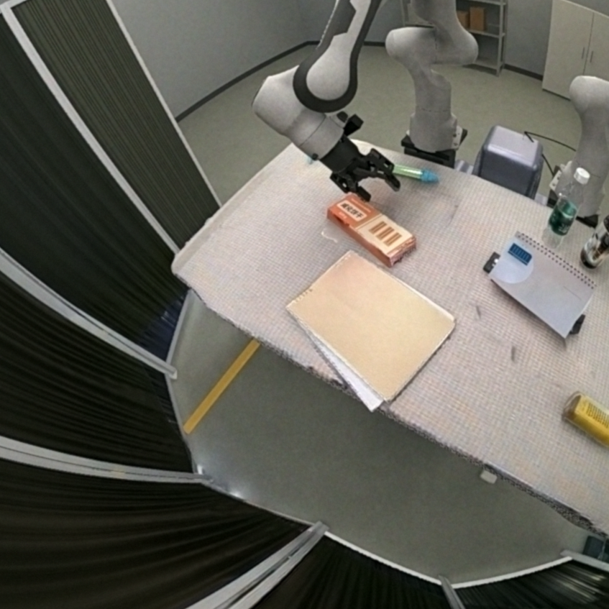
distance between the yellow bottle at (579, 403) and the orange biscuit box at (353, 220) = 64 centimetres
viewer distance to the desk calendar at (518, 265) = 52 centimetres
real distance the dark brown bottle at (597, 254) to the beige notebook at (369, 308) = 58 centimetres
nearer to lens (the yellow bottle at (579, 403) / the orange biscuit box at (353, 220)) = the yellow bottle
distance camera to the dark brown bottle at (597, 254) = 50 centimetres
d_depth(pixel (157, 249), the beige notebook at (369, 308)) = 75 centimetres
